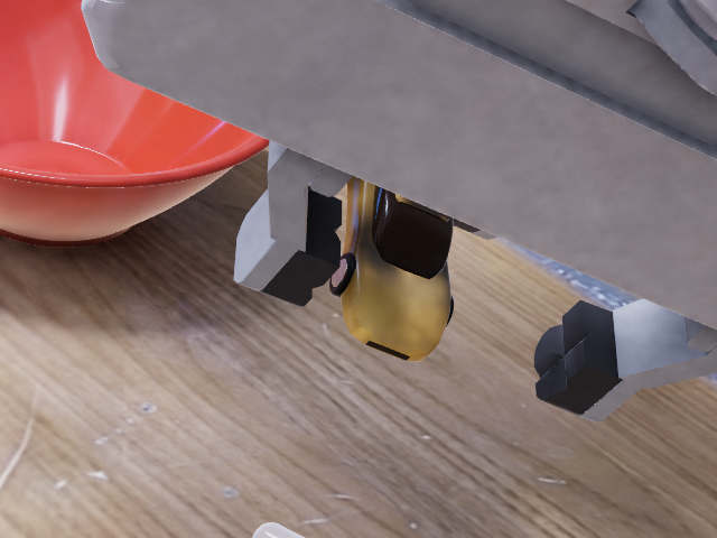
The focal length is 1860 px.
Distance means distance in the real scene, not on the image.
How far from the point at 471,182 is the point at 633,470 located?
0.982 ft

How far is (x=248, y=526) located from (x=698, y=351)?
0.687 feet

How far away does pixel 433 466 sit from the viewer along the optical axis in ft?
1.933

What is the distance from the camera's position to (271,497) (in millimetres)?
563

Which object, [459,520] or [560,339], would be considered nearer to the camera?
[560,339]

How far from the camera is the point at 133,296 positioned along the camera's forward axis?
25.18 inches

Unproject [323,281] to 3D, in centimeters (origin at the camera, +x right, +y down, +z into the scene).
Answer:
(-0.7, 0.3, 36.2)

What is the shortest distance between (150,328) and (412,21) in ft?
1.118

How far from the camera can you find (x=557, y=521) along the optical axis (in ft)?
1.892

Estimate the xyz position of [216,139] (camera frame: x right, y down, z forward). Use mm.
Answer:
(-52, -47, 677)

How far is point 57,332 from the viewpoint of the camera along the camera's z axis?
615mm

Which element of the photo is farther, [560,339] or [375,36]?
[560,339]

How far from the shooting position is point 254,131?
320mm

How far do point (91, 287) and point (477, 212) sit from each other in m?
0.328

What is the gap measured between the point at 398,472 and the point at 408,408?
35mm

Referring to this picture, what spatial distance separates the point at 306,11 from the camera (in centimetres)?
29.8

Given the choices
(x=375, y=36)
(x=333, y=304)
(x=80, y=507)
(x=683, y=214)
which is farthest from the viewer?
(x=333, y=304)

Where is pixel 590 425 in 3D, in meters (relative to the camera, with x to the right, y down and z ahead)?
(0.078, 0.052, 0.623)

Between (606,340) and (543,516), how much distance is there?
199mm

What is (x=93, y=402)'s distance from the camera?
1.924 ft

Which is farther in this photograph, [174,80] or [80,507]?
[80,507]

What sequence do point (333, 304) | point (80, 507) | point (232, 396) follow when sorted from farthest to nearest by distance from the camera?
1. point (333, 304)
2. point (232, 396)
3. point (80, 507)

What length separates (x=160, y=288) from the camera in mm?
647
